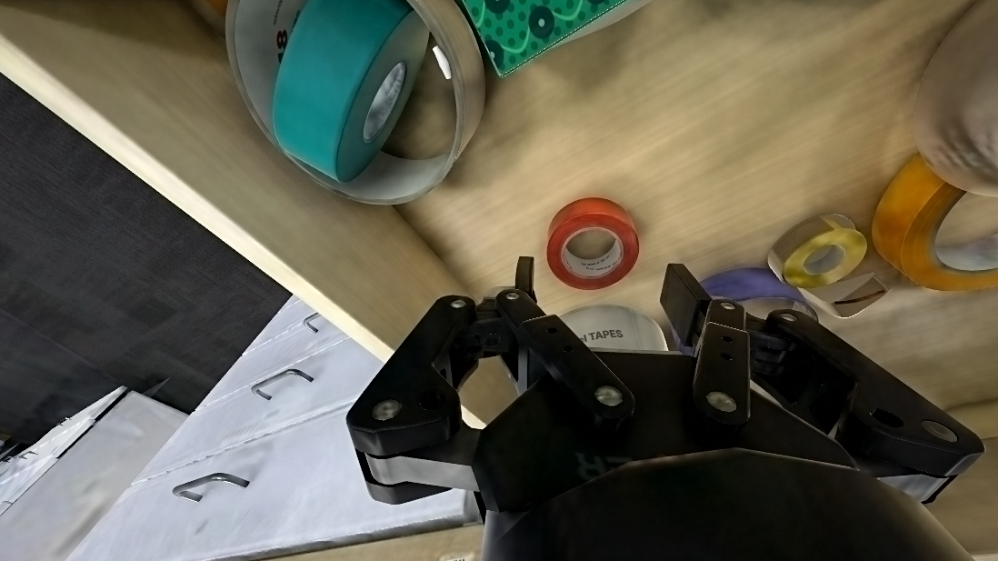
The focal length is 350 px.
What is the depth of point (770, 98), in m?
0.165
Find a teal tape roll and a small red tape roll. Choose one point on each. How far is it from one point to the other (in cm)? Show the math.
Teal tape roll: pixel (333, 96), depth ~ 10.6 cm
Small red tape roll: pixel (580, 213), depth ~ 18.7 cm
Gap across the image ~ 8.5 cm
Depth gap = 18.7 - 10.6 = 8.1 cm
Total distance = sqrt(gap across the image**2 + depth gap**2) = sqrt(8.5**2 + 8.1**2) = 11.7 cm
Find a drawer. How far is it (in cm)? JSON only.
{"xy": [274, 354], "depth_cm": 69.1}
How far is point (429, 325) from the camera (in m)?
0.105
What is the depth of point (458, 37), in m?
0.130
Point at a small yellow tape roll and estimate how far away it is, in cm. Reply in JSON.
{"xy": [816, 251], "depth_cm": 21.7}
